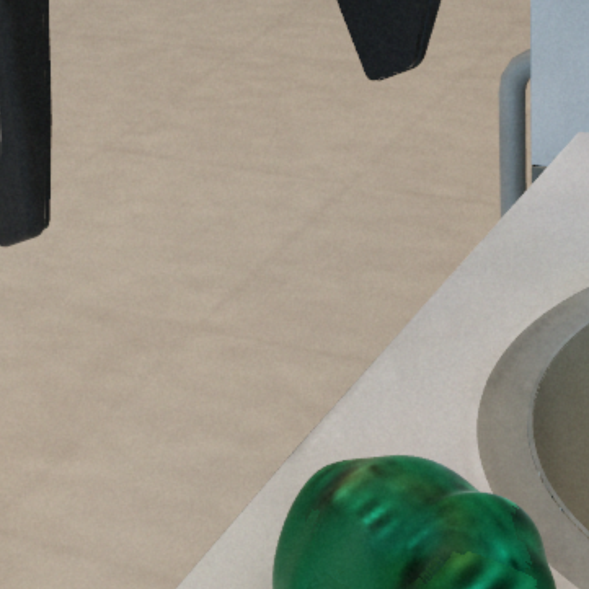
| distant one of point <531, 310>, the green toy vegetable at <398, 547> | Point <531, 310> |
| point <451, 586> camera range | 23.6 centimetres |
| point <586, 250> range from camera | 39.6 centimetres |
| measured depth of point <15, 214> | 21.0 centimetres |
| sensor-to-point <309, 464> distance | 32.5 centimetres |
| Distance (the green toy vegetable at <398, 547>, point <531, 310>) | 14.2 centimetres |
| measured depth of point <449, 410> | 33.8 centimetres |
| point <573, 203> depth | 42.0 centimetres |
